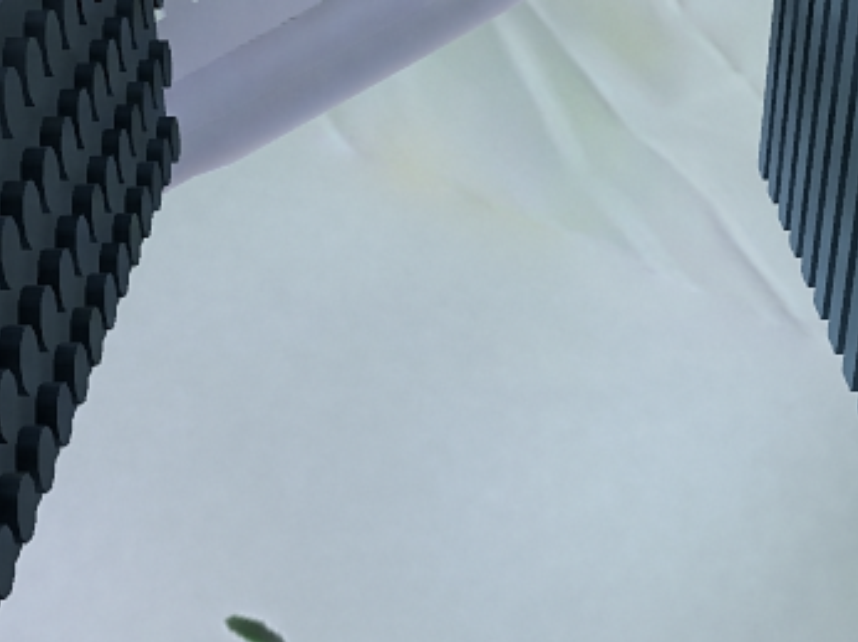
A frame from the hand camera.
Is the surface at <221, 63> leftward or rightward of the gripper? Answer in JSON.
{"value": "left"}
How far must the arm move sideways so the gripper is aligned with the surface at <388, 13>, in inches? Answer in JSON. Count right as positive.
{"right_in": -0.4}
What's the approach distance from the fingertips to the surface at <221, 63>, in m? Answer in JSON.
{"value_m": 0.102}
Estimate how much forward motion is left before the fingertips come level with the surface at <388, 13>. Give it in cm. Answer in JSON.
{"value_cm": 11.4}
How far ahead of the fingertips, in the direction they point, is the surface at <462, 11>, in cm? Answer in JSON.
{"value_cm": 12.1}
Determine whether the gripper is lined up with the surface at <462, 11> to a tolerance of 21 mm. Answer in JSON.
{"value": false}
